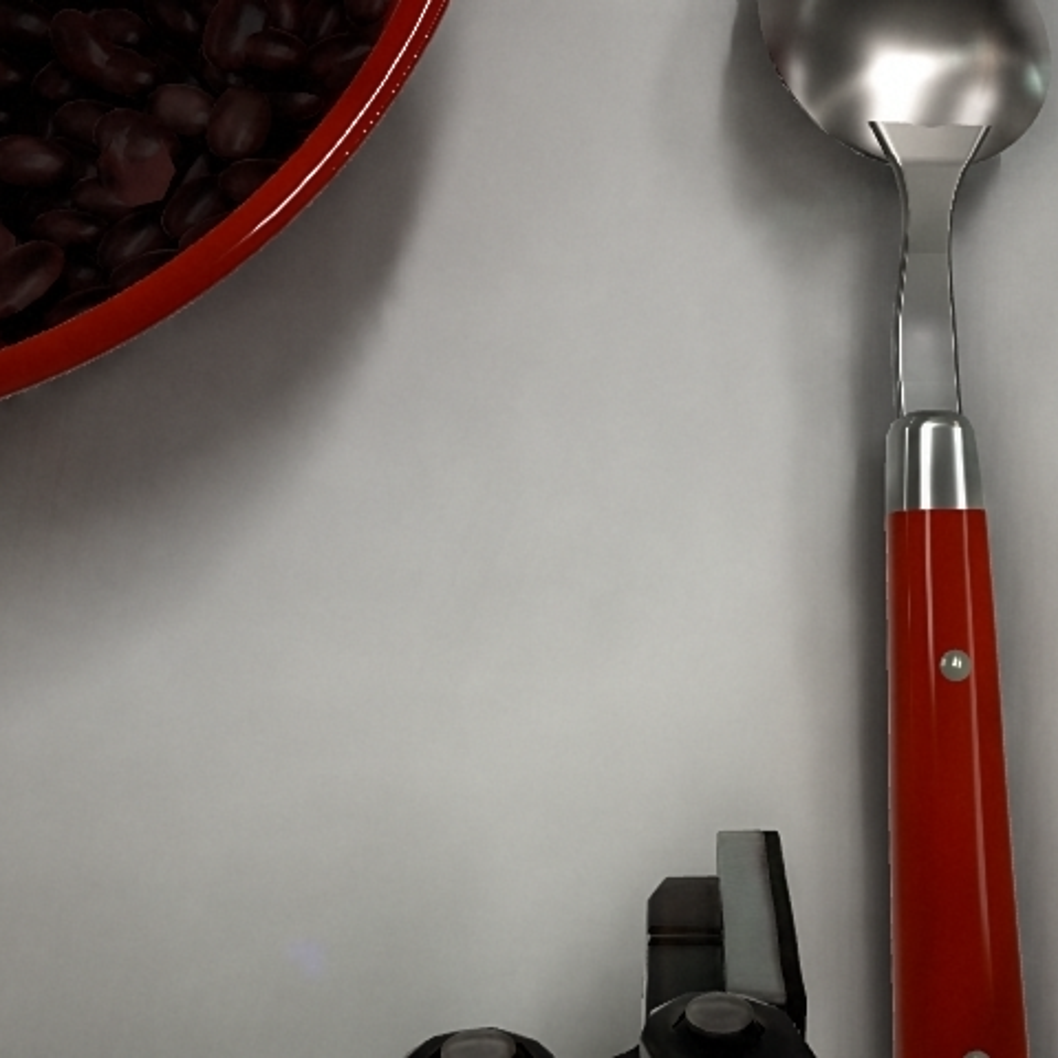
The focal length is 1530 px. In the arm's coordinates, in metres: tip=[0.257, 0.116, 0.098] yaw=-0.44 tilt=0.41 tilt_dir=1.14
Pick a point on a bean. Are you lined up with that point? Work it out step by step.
Bean: at (111, 162)
Where the gripper would land: (913, 901)
Offset right in the image ≈ -0.105 m
Offset up in the image ≈ 0.093 m
Image right, in the arm's axes = (cos(yaw), sin(yaw)) = (cos(-0.44), sin(-0.44)) = (0.905, -0.426)
Image up, in the arm's axes = (-sin(yaw), cos(yaw)) = (0.426, 0.905)
Move = offset right * image right + offset up * image up = -0.105 * (0.905, -0.426) + 0.093 * (0.426, 0.905) = (-0.055, 0.129) m
New position = tip + move = (0.257, 0.116) + (-0.055, 0.129) = (0.202, 0.245) m
Length of the move = sqrt((-0.055)^2 + 0.129^2) = 0.140 m
Lined up (within 0.02 m)? 0.140 >= 0.02, so no
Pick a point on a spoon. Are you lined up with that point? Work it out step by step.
Spoon: at (920, 78)
Where the gripper would land: (913, 901)
Offset right in the image ≈ 0.002 m
Offset up in the image ≈ 0.108 m
Image right, in the arm's axes = (cos(yaw), sin(yaw)) = (cos(-0.44), sin(-0.44)) = (0.905, -0.426)
Image up, in the arm's axes = (-sin(yaw), cos(yaw)) = (0.426, 0.905)
Move = offset right * image right + offset up * image up = 0.002 * (0.905, -0.426) + 0.108 * (0.426, 0.905) = (0.048, 0.097) m
New position = tip + move = (0.257, 0.116) + (0.048, 0.097) = (0.305, 0.213) m
Length of the move = sqrt(0.048^2 + 0.097^2) = 0.108 m
Lined up (within 0.02 m)? 0.108 >= 0.02, so no
